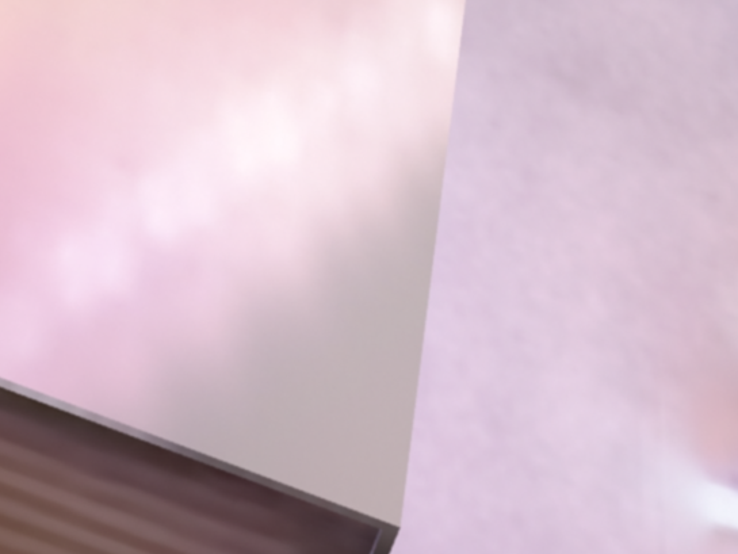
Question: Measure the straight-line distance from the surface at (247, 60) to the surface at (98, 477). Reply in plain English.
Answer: That's roughly 5.6 centimetres.

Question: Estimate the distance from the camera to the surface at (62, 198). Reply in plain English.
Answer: It's 26.5 centimetres away.

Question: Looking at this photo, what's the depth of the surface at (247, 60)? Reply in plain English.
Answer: Roughly 29.0 centimetres.

